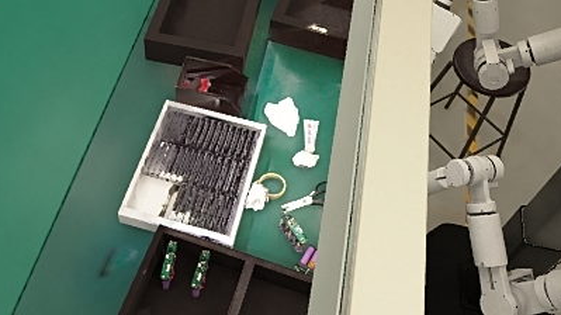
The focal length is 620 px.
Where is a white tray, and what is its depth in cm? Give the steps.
Pixel: (144, 194)
Edge pixels: (141, 158), (248, 189)
Span in the image = √((248 - 141)² + (189 - 158)²) = 111 px
Physical span ≈ 35.9 cm
Depth = focal length × physical span / span in the image = 620 × 35.9 / 111 = 200.5 cm
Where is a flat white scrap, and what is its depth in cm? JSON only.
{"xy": [281, 120], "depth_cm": 216.3}
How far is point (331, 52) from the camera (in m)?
2.350
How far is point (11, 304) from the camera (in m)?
1.727
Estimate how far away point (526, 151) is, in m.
3.060
